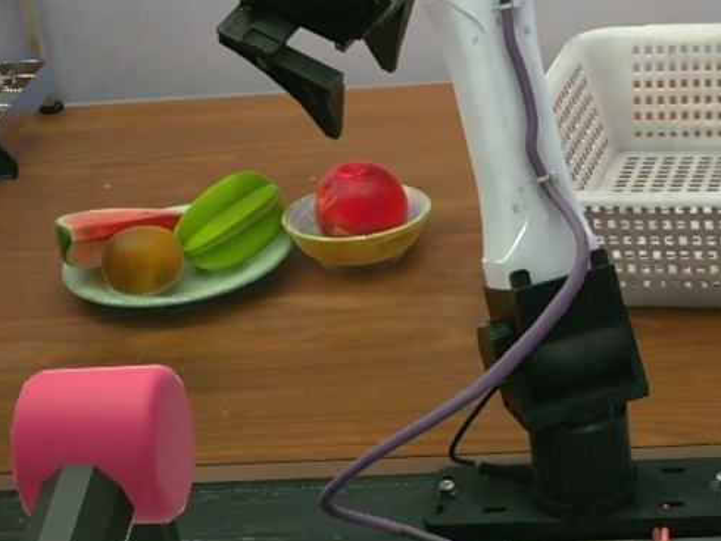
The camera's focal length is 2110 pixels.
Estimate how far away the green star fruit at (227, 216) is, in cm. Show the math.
Actual size ≈ 6.4 cm
Edge pixels: (212, 186), (248, 258)
Size in pixels = sqrt((248 - 212)^2 + (258 - 186)^2) = 80 px
Distance = focal length * actual size / size in pixels = 2110 * 6.4 / 80 = 168.8 cm
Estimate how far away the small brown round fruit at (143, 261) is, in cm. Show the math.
Actual size ≈ 6.3 cm
Edge pixels: (101, 261), (183, 261)
Size in pixels = 183 - 101 = 82 px
Distance = focal length * actual size / size in pixels = 2110 * 6.3 / 82 = 162.1 cm
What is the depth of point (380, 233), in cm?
167.3
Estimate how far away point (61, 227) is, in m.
1.626
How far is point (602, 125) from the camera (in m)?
1.813
